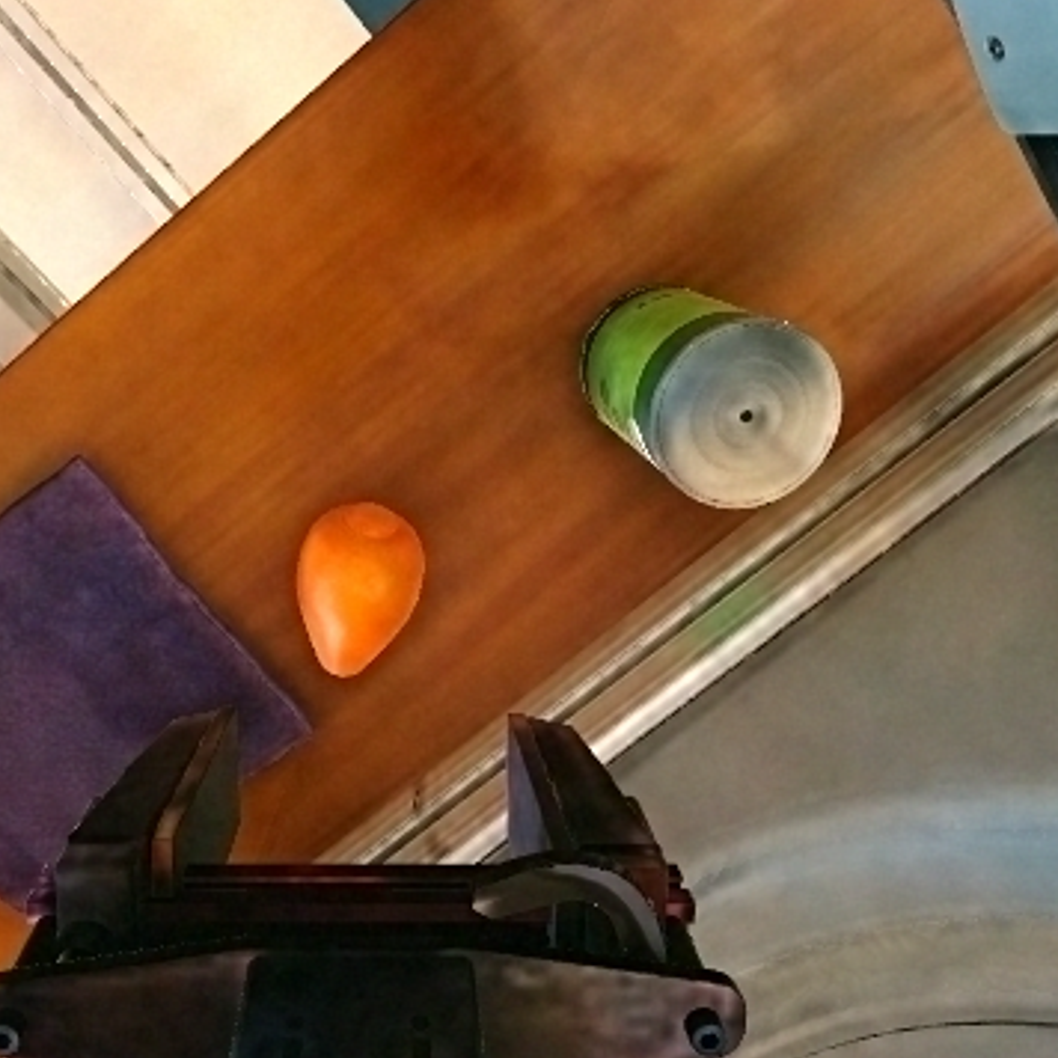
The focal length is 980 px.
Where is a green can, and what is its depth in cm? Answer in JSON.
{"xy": [720, 387], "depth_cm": 21.4}
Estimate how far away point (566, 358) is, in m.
0.268
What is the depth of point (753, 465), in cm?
22.0
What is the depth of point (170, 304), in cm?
25.3
